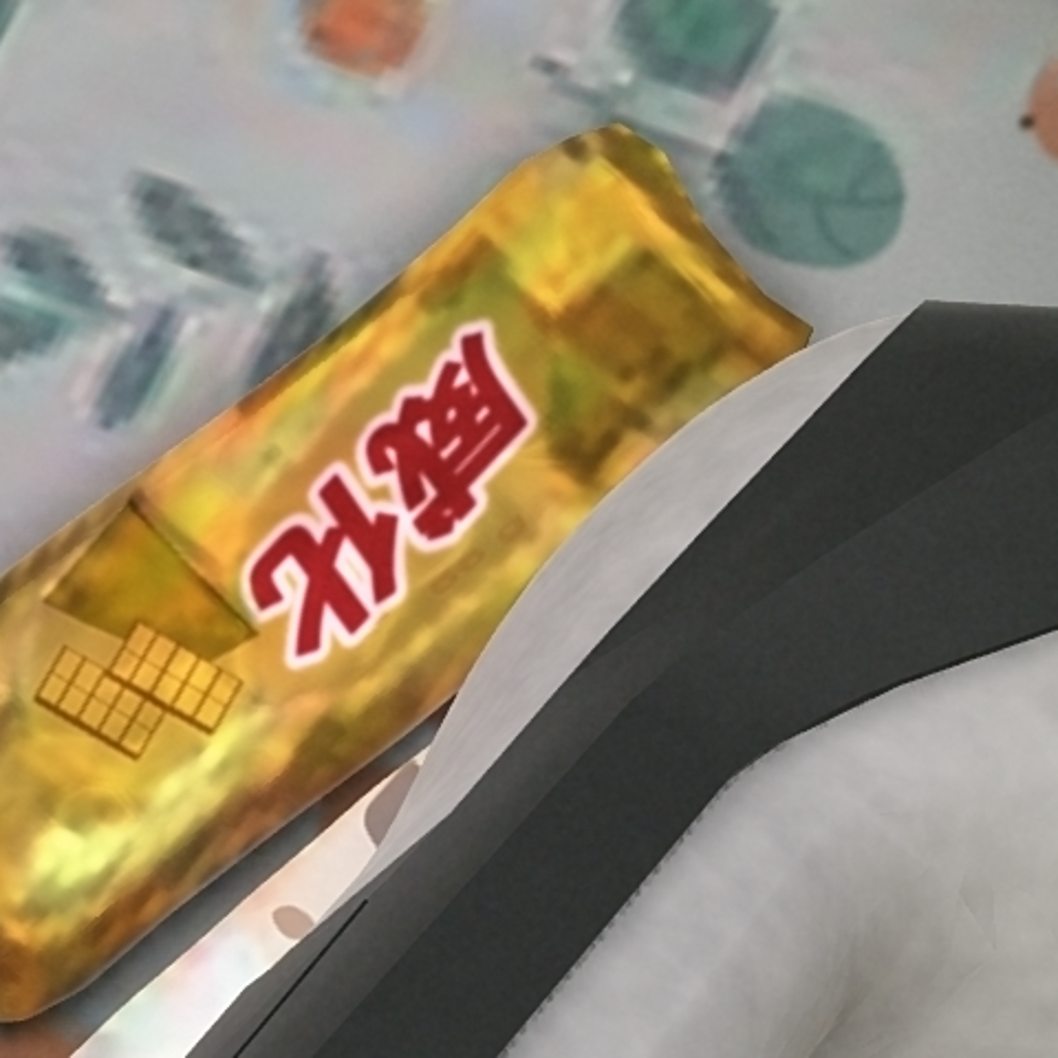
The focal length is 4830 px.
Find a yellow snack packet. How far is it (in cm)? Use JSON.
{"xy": [188, 585], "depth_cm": 84.5}
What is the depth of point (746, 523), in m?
0.412
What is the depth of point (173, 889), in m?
0.836
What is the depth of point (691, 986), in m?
0.366
